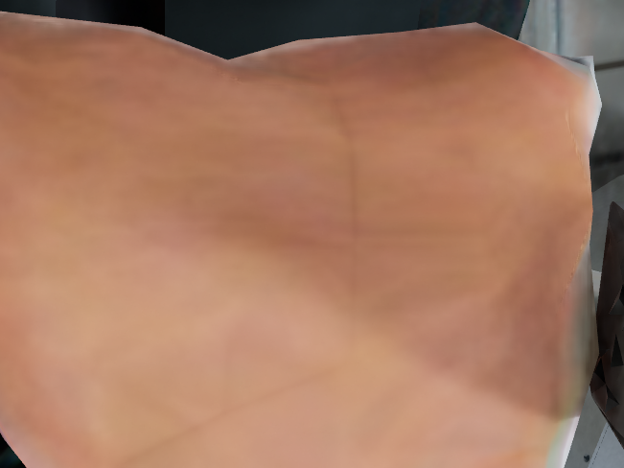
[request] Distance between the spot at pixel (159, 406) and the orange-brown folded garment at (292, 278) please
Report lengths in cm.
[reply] 1.5 centimeters
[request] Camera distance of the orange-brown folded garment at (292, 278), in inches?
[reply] 2.8 inches
